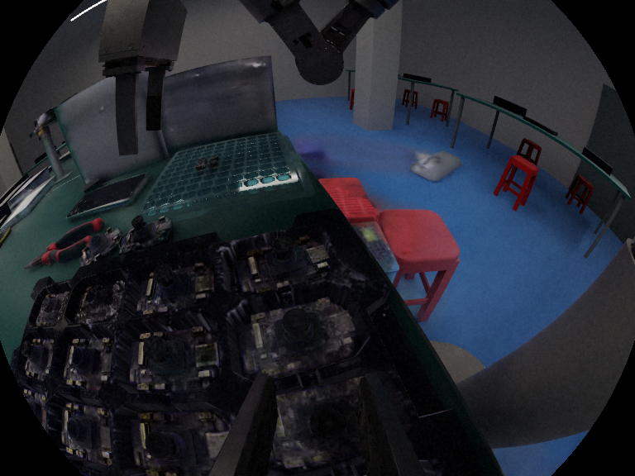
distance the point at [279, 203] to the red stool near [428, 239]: 25.3 inches
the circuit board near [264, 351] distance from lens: 4.4 inches
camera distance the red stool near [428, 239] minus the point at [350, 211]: -10.3 inches
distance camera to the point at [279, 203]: 9.2 inches
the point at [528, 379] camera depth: 5.5 inches
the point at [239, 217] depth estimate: 8.6 inches
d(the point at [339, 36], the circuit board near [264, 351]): 16.2 inches
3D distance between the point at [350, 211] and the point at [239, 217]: 31.5 inches
